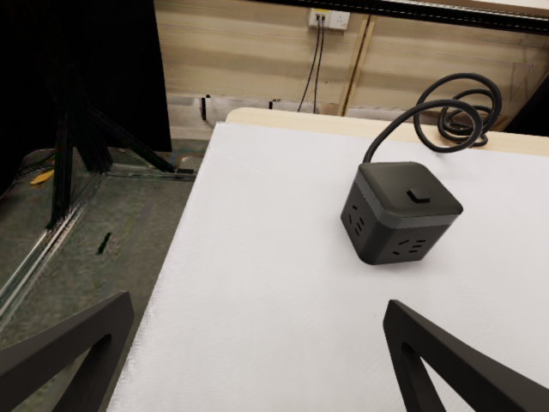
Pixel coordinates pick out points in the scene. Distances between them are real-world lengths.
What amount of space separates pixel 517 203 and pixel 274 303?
28.8 cm

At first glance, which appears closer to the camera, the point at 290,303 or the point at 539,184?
the point at 290,303

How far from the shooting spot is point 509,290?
0.680 ft

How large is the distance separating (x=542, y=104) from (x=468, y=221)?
1.651 m

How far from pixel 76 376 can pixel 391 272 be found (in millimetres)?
197

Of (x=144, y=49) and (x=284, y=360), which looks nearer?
(x=284, y=360)

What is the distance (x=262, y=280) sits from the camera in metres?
0.193

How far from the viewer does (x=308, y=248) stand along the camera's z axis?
0.218 meters

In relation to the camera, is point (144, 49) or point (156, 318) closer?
point (156, 318)

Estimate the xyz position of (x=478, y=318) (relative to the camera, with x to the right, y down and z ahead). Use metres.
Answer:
(0.142, 0.078, 0.188)

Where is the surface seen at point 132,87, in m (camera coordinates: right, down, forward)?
(-0.593, -0.493, 1.123)

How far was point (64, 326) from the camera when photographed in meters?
0.074

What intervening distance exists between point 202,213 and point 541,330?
0.873 ft

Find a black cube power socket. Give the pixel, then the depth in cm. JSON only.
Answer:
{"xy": [378, 219], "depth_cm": 18.4}

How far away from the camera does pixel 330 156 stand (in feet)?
1.044

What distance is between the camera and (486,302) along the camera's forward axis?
19.8 centimetres

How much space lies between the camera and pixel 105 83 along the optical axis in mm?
1119

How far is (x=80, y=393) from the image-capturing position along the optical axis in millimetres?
81
